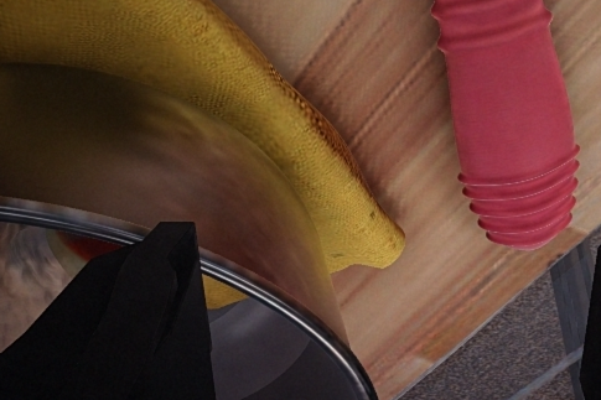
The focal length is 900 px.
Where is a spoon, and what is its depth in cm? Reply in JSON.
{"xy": [519, 56], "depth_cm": 15.0}
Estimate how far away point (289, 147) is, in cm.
16.5
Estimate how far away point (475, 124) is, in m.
0.16
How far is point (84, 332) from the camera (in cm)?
8.6
